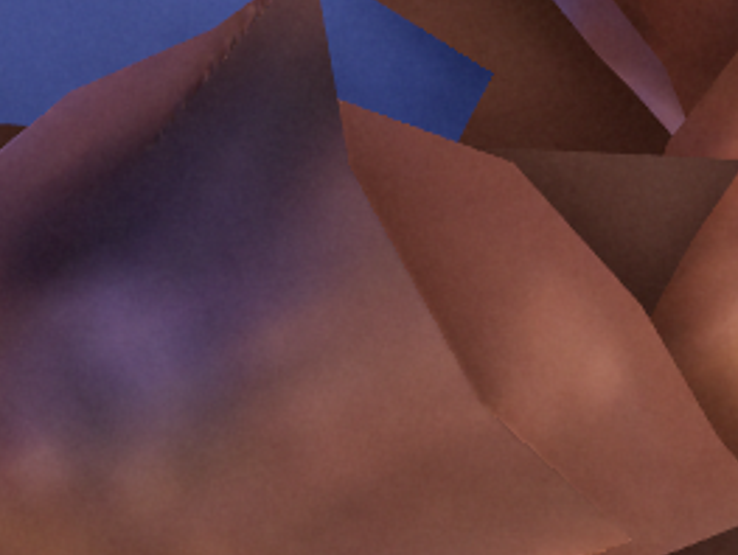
Comparing how far the surface at (51, 54) and the surface at (29, 172) are from the camera, the farther is the surface at (51, 54).
The surface at (506, 23) has a depth from the camera of 0.098 m.
Of the surface at (57, 91) and the surface at (627, 480), the one with the larger depth is the surface at (57, 91).
